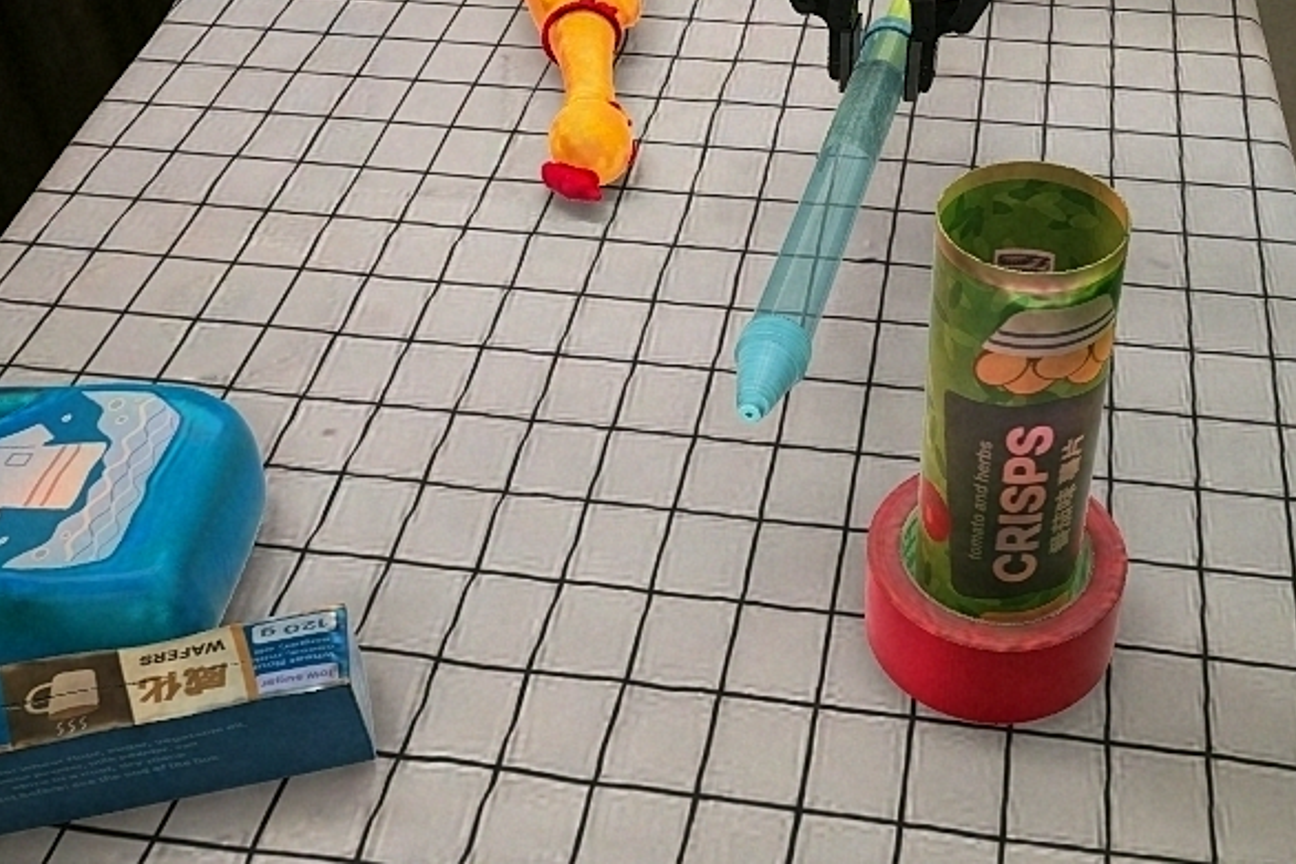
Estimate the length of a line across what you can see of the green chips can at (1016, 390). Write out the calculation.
Actual span ~ 6.2 cm
Opposite edges: (924, 383), (1103, 397)
Span in the image = sqrt((1103 - 924)**2 + (397 - 383)**2) = 180 px
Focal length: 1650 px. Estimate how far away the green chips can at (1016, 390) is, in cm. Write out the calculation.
Depth = focal length * actual span / span in the image = 1650 * 6.2 / 180 = 56.8 cm
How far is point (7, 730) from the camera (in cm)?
58.5
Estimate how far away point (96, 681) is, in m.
0.602
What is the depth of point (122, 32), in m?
1.457
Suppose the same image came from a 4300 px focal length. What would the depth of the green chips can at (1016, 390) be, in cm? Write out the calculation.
Depth = focal length * actual span / span in the image = 4300 * 6.2 / 180 = 148.1 cm
